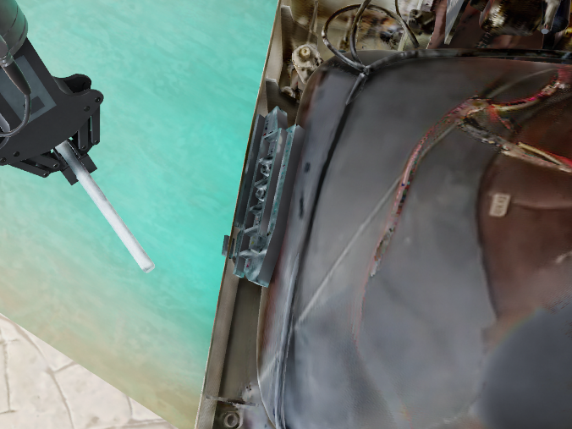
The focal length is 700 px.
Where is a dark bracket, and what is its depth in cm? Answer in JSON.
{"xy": [262, 247], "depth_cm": 48.2}
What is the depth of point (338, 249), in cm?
44.5
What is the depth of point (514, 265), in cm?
37.5
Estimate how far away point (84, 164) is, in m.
0.552
